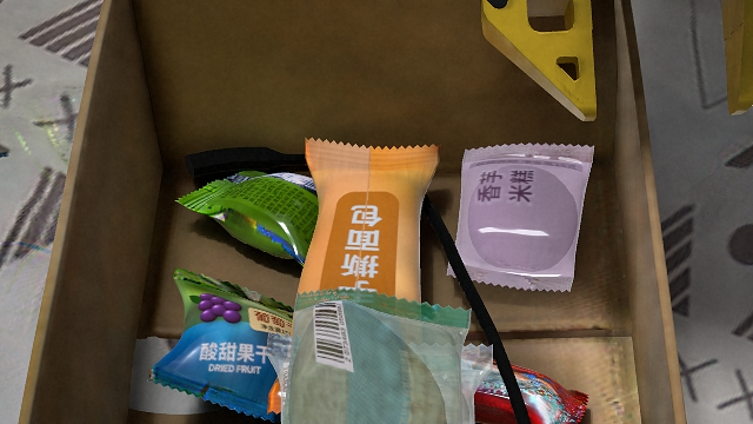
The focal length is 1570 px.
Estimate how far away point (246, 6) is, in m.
0.468
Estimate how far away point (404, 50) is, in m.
0.479
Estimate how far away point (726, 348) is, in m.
0.468
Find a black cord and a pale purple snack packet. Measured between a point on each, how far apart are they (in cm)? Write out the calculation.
Black cord: pixel (462, 277), depth ≈ 45.6 cm
Pale purple snack packet: pixel (514, 223), depth ≈ 46.7 cm
Gap across the image ≈ 2.2 cm
Depth gap = 46.7 − 45.6 = 1.1 cm
Straight-line distance = √(gap across the image² + depth gap²) = √(2.2² + 1.1²) = 2.5 cm
